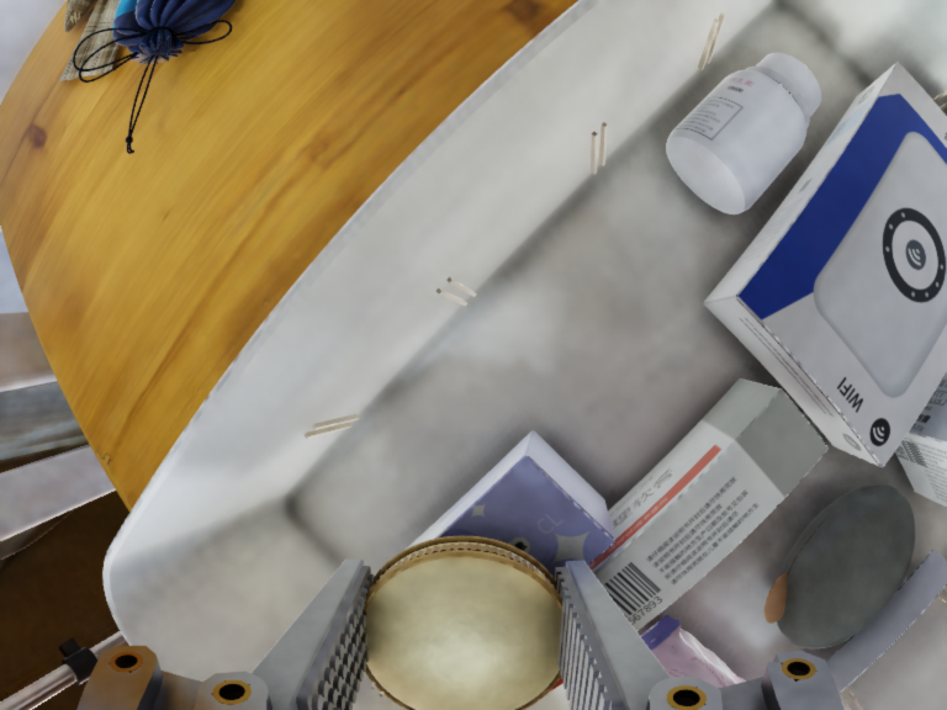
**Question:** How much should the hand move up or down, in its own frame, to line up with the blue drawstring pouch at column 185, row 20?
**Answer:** up: 215 millimeters

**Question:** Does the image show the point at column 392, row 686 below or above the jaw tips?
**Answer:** below

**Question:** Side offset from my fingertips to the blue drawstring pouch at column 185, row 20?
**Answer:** left: 128 millimeters

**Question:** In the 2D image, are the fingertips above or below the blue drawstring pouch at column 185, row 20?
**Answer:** below

